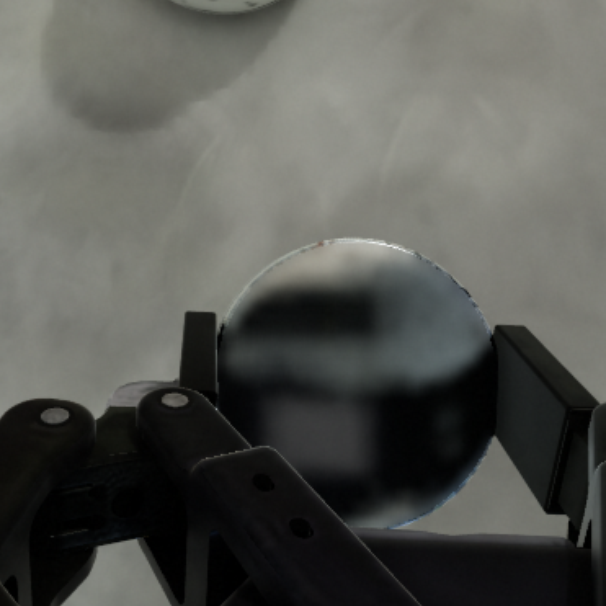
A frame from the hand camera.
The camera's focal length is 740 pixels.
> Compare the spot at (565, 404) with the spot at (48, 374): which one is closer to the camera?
The spot at (565, 404)
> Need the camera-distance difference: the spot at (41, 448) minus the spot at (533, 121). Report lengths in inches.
About -6.8 inches
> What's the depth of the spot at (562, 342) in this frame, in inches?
About 10.8 inches
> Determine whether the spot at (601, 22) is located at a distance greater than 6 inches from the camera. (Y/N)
Y
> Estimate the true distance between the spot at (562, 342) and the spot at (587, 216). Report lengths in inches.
About 1.8 inches
